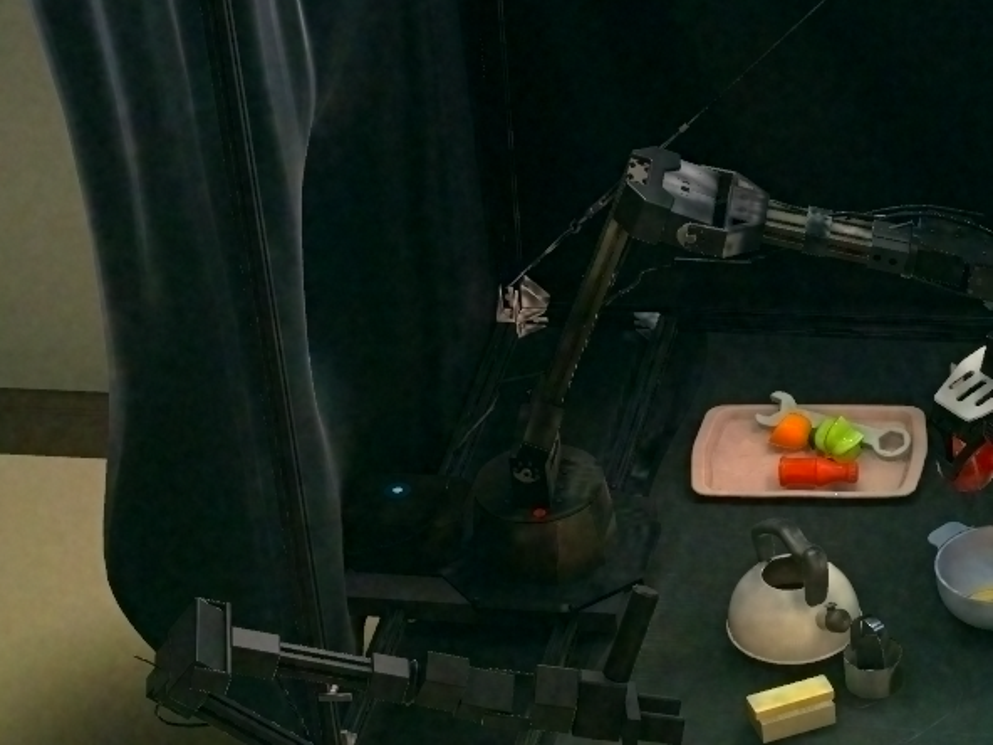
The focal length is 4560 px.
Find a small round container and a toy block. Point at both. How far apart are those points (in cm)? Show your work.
Small round container: at (866, 683), depth ≈ 411.1 cm
Toy block: at (805, 717), depth ≈ 408.2 cm
Offset in the image plane ≈ 6.4 cm
Depth offset = 411.1 − 408.2 = 2.9 cm
Straight-line distance = √(offset in the image plane² + depth offset²) = √(6.4² + 2.9²) = 7.0 cm
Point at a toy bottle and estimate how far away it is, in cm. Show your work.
Position in the image: (787, 474)
Edges: (778, 471), (858, 471)
Size in pixels = 858 − 778 = 80 px
Physical size ≈ 7.7 cm
Distance = focal length × physical size ÷ size in pixels = 4560 × 7.7 ÷ 80 = 438.9 cm
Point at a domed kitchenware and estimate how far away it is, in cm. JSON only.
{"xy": [819, 608], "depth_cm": 414.8}
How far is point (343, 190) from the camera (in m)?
4.30
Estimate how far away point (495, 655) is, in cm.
424.3
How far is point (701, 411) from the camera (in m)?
4.53
